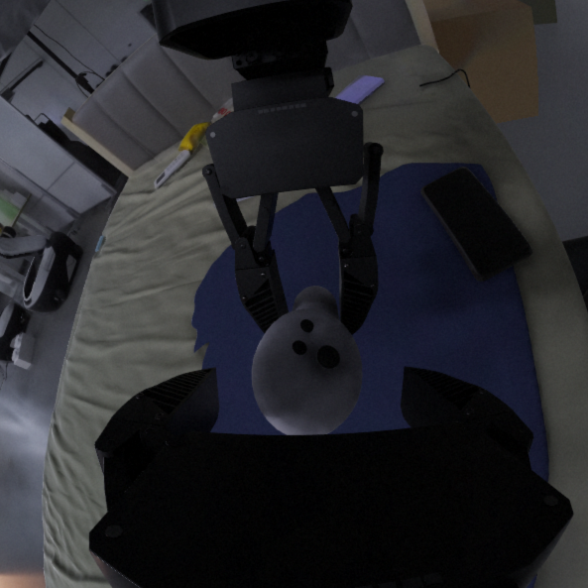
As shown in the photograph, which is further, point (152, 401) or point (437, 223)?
point (437, 223)

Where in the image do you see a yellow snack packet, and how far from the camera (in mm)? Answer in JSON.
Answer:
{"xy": [189, 137], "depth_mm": 835}

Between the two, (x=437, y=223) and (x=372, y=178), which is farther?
(x=437, y=223)

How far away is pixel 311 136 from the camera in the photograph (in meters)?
0.14

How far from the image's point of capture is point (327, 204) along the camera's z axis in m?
0.17

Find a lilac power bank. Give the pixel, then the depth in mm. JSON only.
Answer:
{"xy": [366, 86], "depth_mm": 580}

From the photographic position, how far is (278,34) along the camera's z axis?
8.8 centimetres

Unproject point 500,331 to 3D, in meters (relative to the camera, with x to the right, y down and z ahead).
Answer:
(0.217, 0.041, 0.282)

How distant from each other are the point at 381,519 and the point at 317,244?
17.01 inches

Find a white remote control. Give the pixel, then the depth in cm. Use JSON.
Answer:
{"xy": [167, 176], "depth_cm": 85.6}

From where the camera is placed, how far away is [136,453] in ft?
0.28

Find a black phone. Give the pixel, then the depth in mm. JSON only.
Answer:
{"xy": [466, 226], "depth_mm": 339}

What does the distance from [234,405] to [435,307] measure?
0.28 meters

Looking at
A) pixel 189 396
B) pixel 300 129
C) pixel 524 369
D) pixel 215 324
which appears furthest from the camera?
pixel 215 324

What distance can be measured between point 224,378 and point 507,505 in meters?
0.43

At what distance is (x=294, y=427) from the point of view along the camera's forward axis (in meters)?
0.14

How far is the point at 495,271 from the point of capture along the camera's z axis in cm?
30.2

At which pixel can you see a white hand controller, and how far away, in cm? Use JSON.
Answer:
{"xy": [294, 356], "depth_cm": 16.1}

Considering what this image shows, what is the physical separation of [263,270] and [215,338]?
0.31m

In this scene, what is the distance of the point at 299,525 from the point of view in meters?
0.04

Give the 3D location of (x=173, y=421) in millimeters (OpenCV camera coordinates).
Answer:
(-42, 45, 99)

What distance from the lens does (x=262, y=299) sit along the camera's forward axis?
0.20 m
